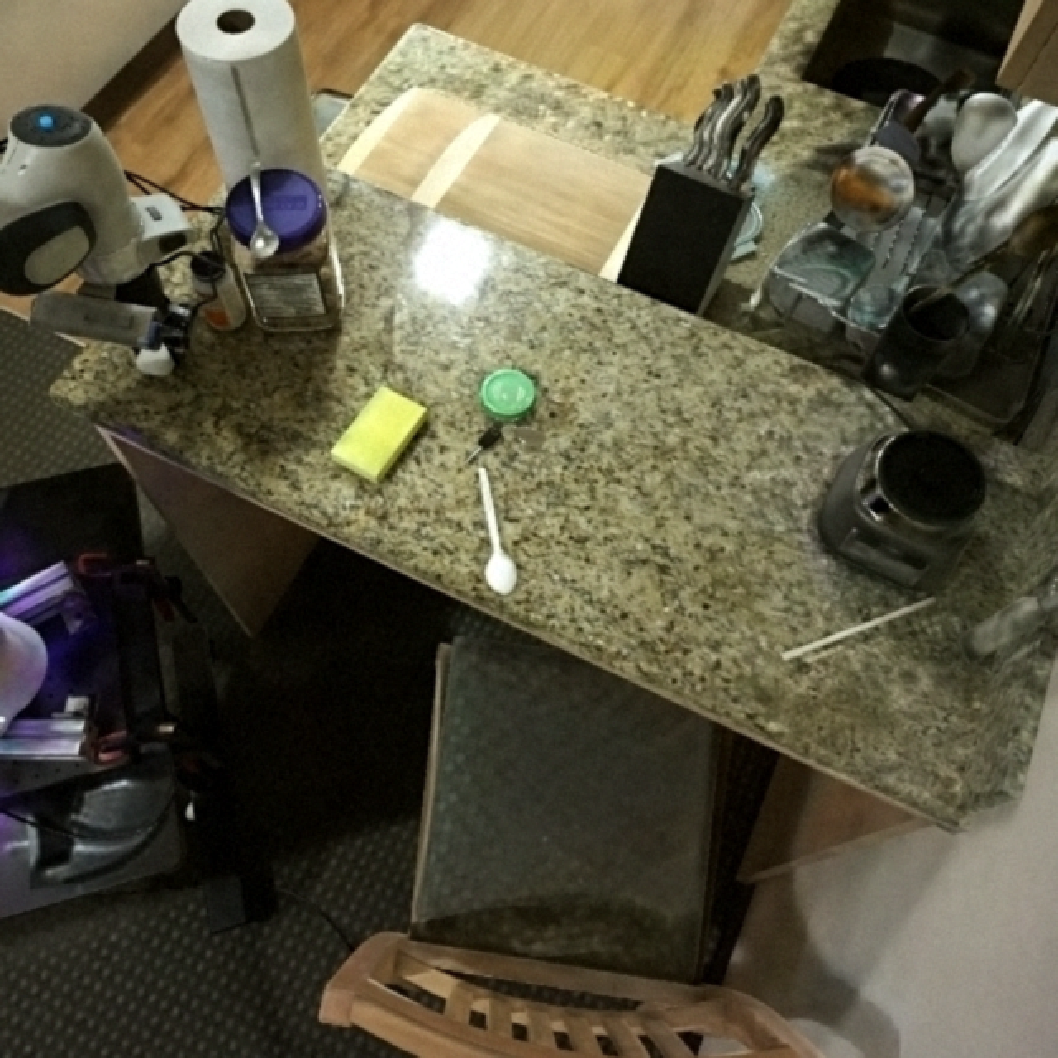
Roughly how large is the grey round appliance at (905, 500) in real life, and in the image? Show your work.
Physical span ≈ 18.1 cm
Endpoints: (869, 573), (940, 431)
Span in pixels = √((940 − 869)² + (573 − 431)²) = 159 px
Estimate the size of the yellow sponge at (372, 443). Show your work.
Physical span ≈ 11.6 cm
Endpoints: (352, 471), (405, 398)
Span in pixels = √((405 − 352)² + (471 − 398)²) = 90 px
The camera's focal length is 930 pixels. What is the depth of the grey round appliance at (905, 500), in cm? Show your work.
Distance from the camera = focal length × physical span ÷ span in pixels = 930 × 18.1 ÷ 159 = 105.9 cm
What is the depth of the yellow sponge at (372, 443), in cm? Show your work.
Distance from the camera = focal length × physical span ÷ span in pixels = 930 × 11.6 ÷ 90 = 119.9 cm
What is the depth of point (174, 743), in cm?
127.0
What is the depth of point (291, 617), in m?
2.08
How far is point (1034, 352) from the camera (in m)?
1.40
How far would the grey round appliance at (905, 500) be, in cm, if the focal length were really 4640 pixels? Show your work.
Distance from the camera = focal length × physical span ÷ span in pixels = 4640 × 18.1 ÷ 159 = 528.2 cm
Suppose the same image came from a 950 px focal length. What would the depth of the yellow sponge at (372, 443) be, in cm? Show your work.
Distance from the camera = focal length × physical span ÷ span in pixels = 950 × 11.6 ÷ 90 = 122.4 cm
